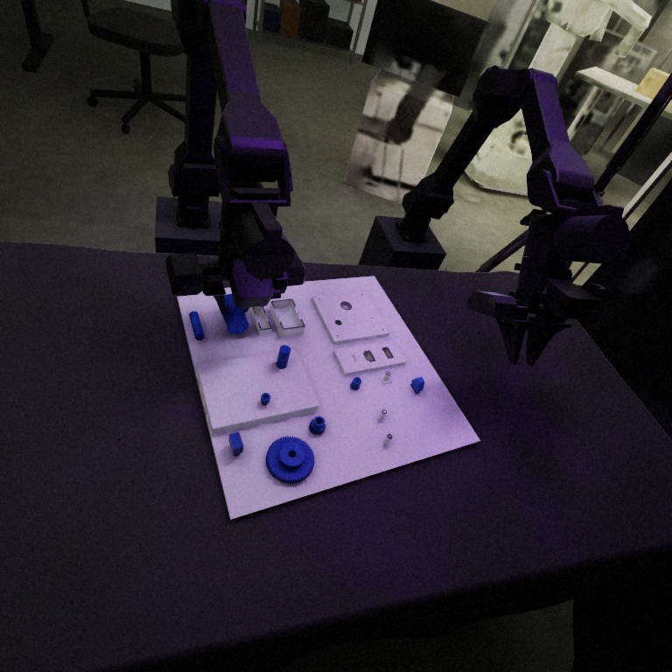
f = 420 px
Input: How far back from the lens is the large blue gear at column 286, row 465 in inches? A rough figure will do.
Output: 21 inches
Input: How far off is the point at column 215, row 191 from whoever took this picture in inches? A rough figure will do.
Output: 32 inches
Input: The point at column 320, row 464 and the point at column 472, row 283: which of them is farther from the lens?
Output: the point at column 472, row 283
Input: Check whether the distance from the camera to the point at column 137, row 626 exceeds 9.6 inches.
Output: yes
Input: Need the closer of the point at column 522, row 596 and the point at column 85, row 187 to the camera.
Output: the point at column 522, row 596
